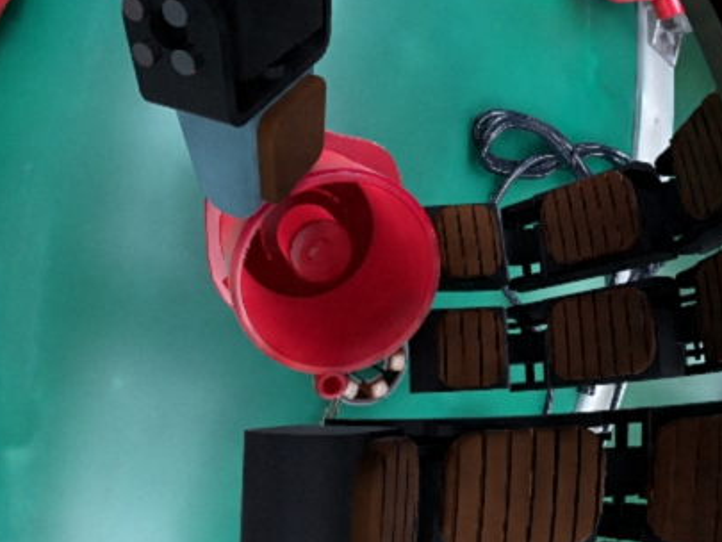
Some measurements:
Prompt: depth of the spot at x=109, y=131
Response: approximately 15.3 cm

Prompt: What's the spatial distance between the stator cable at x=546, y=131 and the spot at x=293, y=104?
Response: approximately 17.4 cm

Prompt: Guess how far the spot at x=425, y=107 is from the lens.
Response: approximately 20.2 cm

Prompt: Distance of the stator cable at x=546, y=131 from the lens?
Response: approximately 21.1 cm

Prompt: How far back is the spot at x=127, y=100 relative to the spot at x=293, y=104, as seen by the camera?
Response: approximately 8.2 cm

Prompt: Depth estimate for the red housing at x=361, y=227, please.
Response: approximately 13.7 cm

